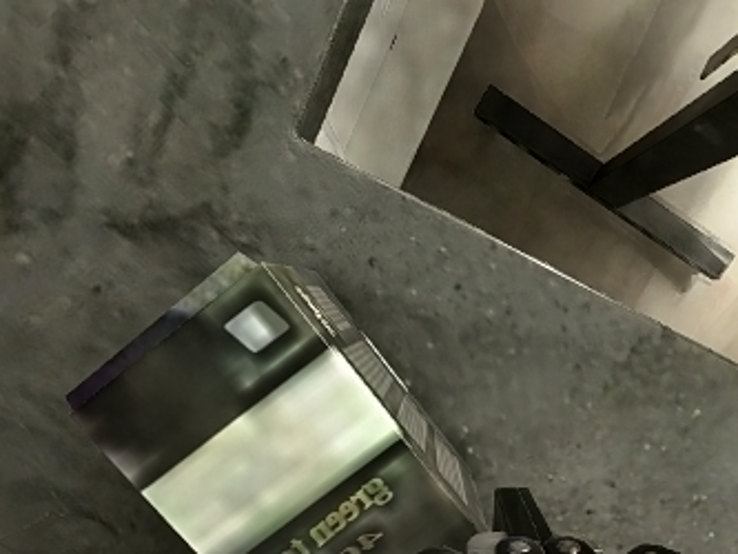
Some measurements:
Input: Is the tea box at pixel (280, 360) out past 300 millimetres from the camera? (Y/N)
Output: N.
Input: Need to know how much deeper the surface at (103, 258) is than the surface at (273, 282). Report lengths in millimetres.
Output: 95 millimetres.
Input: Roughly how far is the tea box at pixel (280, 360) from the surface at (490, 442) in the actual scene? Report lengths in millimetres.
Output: 132 millimetres.
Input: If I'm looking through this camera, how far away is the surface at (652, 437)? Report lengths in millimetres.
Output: 237 millimetres.
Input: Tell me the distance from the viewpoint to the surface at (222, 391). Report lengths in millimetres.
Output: 174 millimetres.
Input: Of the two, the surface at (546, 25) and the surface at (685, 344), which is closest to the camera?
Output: The surface at (685, 344).
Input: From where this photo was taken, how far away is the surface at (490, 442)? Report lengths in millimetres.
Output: 246 millimetres.
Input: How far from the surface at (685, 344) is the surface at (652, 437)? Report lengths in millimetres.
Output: 52 millimetres.
